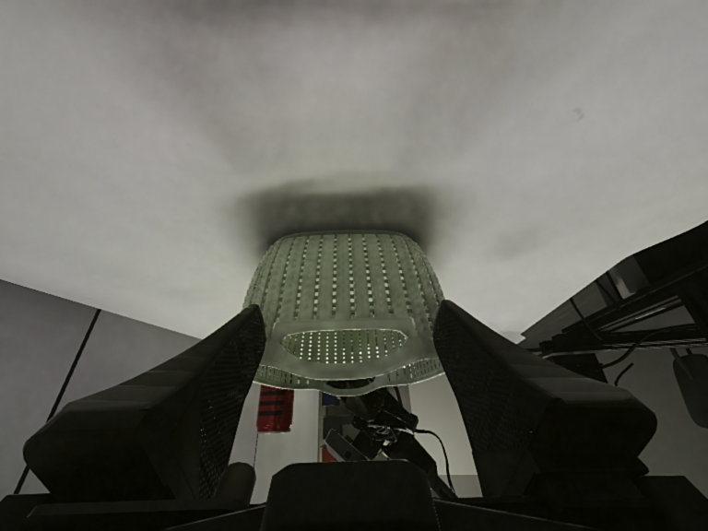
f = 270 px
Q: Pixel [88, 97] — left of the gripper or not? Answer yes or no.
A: Yes
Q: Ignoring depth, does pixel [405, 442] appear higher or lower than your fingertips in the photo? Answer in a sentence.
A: Pixel [405, 442] is lower in the photo.
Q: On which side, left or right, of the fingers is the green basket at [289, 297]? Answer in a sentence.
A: The green basket at [289, 297] lies to the gripper's left.
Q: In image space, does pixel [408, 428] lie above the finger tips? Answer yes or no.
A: No.
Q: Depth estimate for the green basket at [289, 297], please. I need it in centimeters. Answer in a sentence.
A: The green basket at [289, 297] lies at roughly 15.9cm from the camera.
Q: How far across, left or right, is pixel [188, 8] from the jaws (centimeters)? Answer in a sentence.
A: The lateral move that lines the hand up with pixel [188, 8] is 5.2cm to the left.
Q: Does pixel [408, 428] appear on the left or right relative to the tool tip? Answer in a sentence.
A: For alignment with pixel [408, 428], the direction of travel is right.
